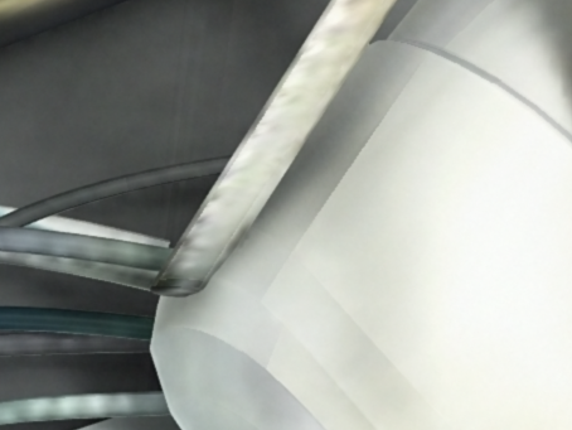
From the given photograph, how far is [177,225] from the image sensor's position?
0.29 m

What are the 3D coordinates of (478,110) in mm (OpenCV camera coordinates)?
(27, -15, 175)

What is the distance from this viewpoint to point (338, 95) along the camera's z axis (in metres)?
0.20

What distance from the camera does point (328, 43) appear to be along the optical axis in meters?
0.17

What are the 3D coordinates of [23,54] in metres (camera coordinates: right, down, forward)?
(-0.063, -0.038, 0.286)

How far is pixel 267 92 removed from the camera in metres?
0.29

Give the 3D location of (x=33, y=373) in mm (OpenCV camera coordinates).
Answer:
(-60, 38, 283)

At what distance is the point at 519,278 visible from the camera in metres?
0.17

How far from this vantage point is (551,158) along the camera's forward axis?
0.17m

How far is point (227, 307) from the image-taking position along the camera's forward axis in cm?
18.5

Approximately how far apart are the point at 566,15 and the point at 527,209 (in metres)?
0.04

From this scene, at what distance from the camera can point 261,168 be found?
181mm

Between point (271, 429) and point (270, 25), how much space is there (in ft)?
0.44

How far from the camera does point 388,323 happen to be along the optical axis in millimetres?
170
